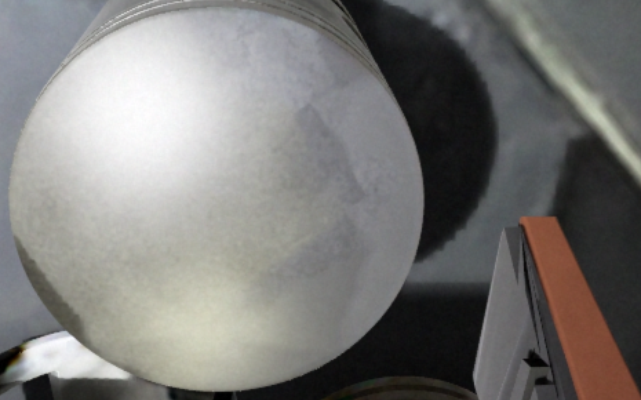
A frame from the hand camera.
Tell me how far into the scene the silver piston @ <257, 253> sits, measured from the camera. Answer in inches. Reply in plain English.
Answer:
The distance from the camera to the silver piston @ <257, 253> is 5.1 in.
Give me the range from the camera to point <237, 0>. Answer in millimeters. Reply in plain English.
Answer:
The range from the camera to point <237, 0> is 130 mm.
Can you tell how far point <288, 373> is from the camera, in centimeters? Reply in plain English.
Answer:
From where the picture was taken, point <288, 373> is about 14.3 cm away.
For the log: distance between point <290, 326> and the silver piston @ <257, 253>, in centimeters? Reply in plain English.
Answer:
The distance from point <290, 326> to the silver piston @ <257, 253> is 1.3 cm.
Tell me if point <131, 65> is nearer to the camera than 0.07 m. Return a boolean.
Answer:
false
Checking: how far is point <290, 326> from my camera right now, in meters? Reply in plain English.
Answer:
In this image, the depth of point <290, 326> is roughly 0.137 m.
